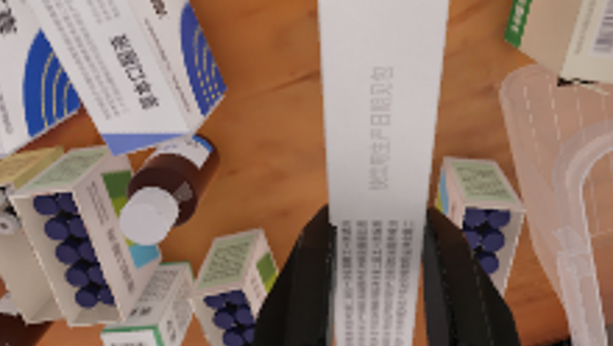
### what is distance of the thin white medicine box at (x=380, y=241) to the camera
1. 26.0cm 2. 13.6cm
2

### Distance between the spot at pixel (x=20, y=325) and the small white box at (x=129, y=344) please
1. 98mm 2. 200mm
1

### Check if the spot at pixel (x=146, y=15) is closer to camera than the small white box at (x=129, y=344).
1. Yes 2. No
1

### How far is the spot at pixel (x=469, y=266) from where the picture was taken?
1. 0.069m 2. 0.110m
2

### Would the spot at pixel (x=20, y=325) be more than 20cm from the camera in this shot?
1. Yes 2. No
1

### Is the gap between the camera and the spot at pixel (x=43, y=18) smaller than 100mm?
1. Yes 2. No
2

